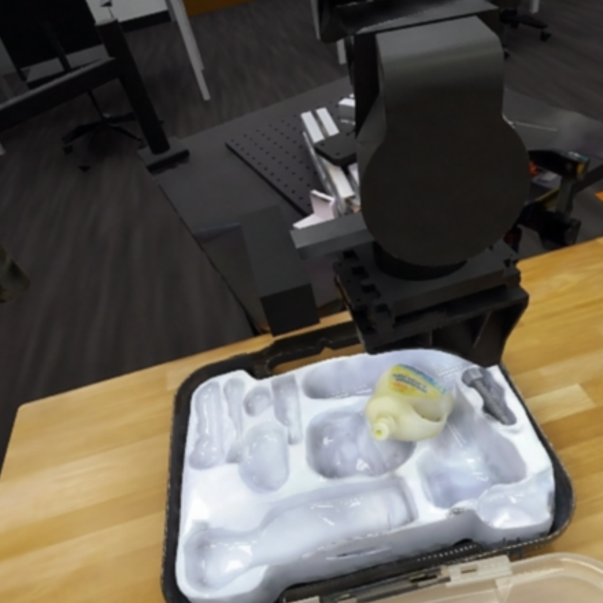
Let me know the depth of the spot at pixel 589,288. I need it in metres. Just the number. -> 0.486
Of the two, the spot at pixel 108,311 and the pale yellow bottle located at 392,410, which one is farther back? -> spot at pixel 108,311
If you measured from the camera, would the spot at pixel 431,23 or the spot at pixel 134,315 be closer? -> spot at pixel 431,23
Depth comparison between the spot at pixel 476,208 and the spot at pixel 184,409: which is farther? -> spot at pixel 184,409
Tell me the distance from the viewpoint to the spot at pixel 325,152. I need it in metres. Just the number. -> 0.656
